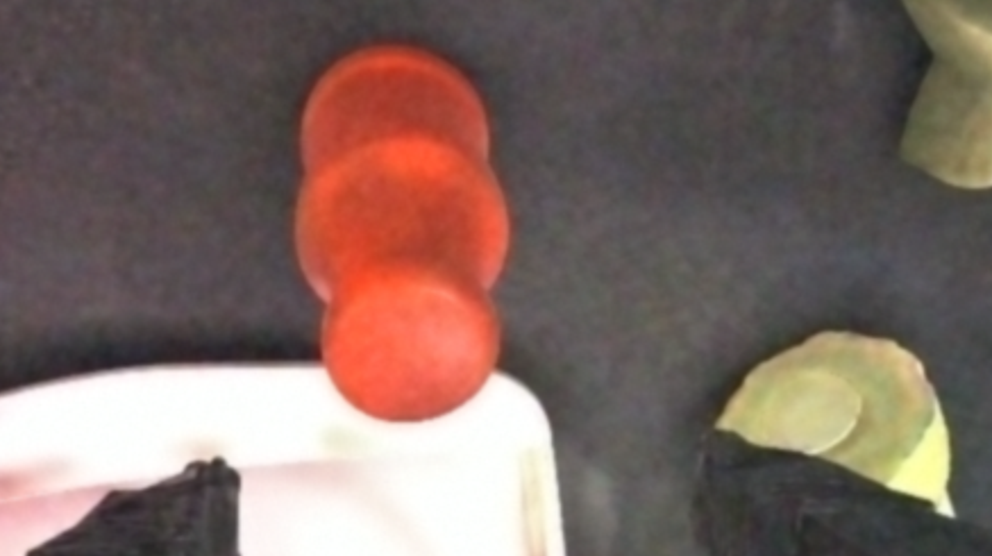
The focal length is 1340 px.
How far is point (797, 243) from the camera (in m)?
0.23
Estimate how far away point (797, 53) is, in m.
0.22
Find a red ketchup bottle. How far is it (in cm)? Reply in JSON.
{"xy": [393, 157], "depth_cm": 17.6}
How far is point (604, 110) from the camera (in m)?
0.22
